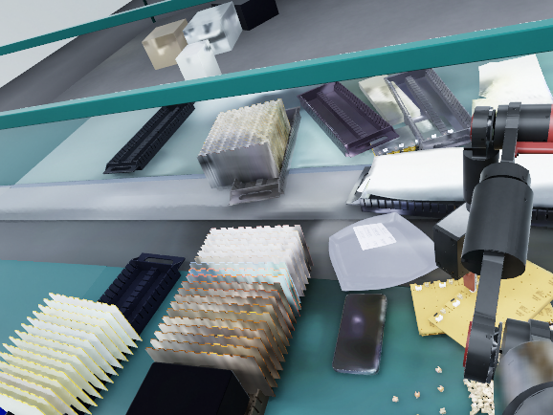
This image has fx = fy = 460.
How far does the camera sit from the white sheet at column 424, row 170?
1014 millimetres
Check whether the distance from the camera to the translucent plastic bag at column 367, row 243 is below 2000 millimetres. Write 1 for yes and 0 for no.
1
What depth does the camera see the surface at column 330, row 380 at?
735 millimetres
Which one is closer to the lens, the surface at column 313, row 141 or the surface at column 517, row 165, in this image?
The surface at column 517, row 165
From the camera's point of view, which is nearer: the surface at column 39, row 369 or the surface at column 19, row 296?
The surface at column 39, row 369
Please compare the surface at column 122, row 190 and the surface at column 545, row 252 and say which is nearer to the camera.
The surface at column 545, row 252
